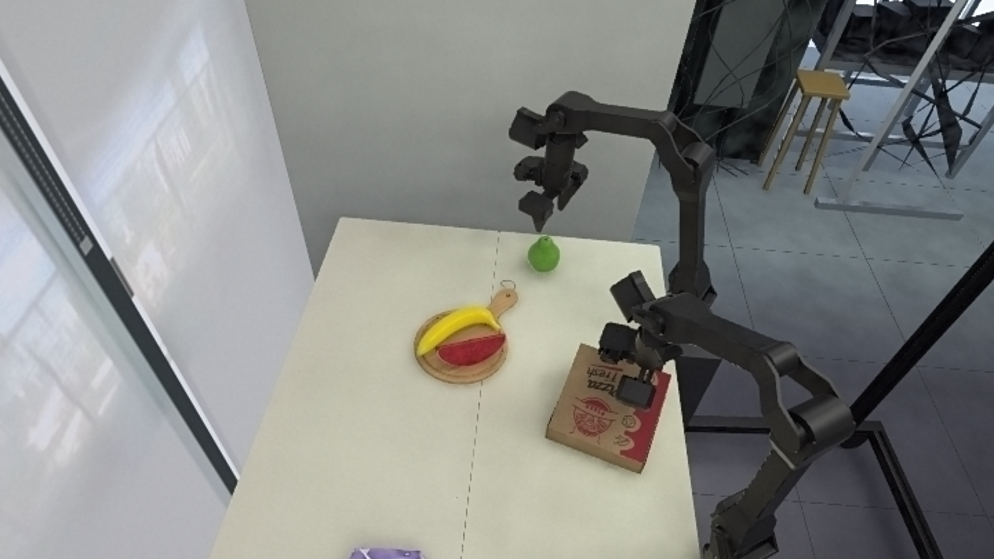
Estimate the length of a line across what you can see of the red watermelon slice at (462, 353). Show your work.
Real size: about 12.8 cm
Endpoints: (439, 358), (503, 346)
Size in the image = sqrt((503 - 439)^2 + (358 - 346)^2) = 65 px
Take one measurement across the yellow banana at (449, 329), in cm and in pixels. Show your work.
Real size: about 15.3 cm
Endpoints: (422, 338), (492, 316)
Size in the image = sqrt((492 - 422)^2 + (338 - 316)^2) = 73 px
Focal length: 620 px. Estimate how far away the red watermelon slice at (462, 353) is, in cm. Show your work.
Depth = focal length * real size / size in the image = 620 * 12.8 / 65 = 122.1 cm
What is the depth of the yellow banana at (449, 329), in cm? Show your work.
Depth = focal length * real size / size in the image = 620 * 15.3 / 73 = 129.9 cm
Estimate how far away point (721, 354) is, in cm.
79.5
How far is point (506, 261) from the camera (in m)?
1.432
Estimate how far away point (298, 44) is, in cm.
146.8
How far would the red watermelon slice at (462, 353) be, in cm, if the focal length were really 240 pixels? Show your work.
Depth = focal length * real size / size in the image = 240 * 12.8 / 65 = 47.3 cm
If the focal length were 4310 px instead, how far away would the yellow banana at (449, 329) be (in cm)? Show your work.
Depth = focal length * real size / size in the image = 4310 * 15.3 / 73 = 903.3 cm
